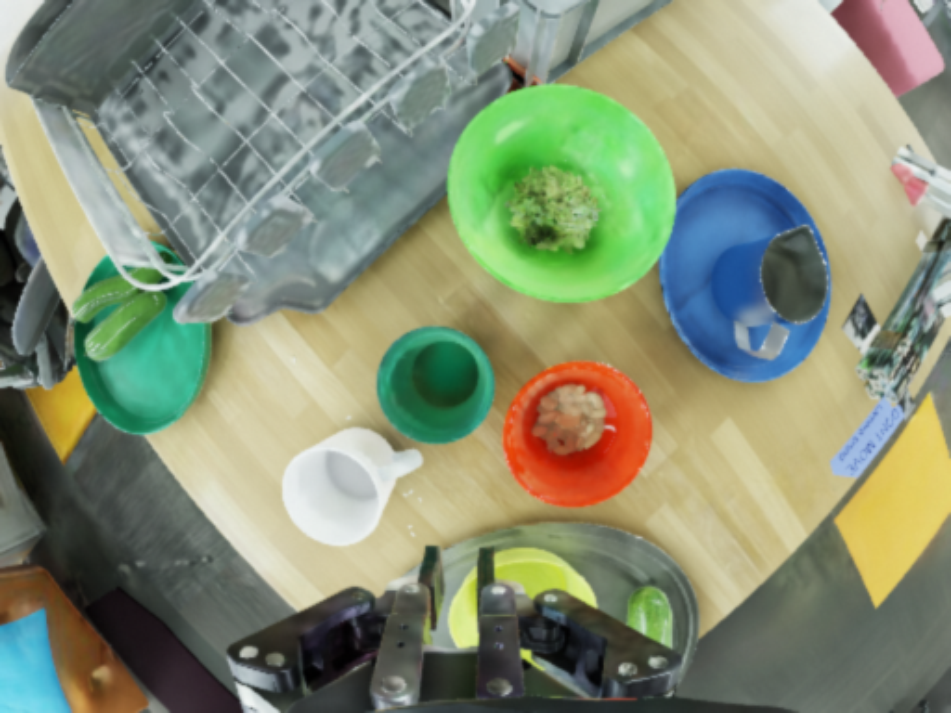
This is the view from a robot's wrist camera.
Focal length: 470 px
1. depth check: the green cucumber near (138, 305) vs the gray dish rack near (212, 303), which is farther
The green cucumber.
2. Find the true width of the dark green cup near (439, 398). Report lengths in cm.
It measures about 7.5 centimetres.
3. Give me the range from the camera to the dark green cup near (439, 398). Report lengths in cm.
Close to 37.2 centimetres.
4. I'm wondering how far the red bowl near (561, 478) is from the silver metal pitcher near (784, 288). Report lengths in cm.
I get 25.2 centimetres.
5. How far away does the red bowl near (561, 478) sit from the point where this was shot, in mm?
The depth is 354 millimetres.
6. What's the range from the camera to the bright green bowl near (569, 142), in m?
I'd say 0.341 metres.
